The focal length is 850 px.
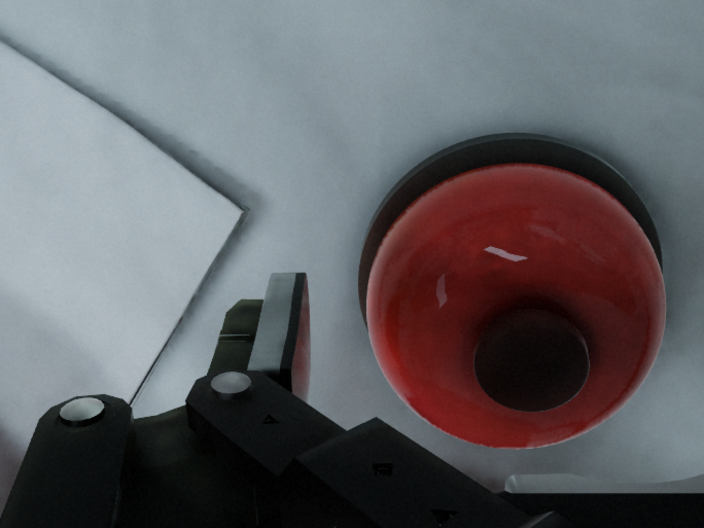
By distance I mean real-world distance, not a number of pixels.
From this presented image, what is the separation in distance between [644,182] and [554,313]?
0.169ft

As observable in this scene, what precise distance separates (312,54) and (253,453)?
0.364ft

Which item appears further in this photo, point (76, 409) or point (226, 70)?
point (226, 70)

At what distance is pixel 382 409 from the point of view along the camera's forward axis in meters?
0.224

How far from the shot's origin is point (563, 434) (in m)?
0.184

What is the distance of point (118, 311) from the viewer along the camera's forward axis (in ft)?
0.688

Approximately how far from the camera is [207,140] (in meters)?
0.197

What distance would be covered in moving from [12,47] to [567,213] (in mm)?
127

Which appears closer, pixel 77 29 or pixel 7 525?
pixel 7 525

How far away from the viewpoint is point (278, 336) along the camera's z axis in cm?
13.1

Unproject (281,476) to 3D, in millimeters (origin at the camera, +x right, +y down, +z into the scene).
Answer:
(-8, 24, 97)

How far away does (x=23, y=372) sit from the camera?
21.8cm

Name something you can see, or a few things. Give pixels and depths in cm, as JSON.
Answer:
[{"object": "red kitchen timer", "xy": [532, 259], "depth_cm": 16.6}]

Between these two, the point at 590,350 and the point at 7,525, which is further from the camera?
the point at 590,350

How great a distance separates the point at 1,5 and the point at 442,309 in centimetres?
11.7

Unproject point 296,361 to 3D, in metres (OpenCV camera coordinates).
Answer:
(-0.008, 0.015, 0.129)

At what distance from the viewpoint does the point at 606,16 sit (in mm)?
183

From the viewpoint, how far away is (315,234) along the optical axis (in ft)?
0.673
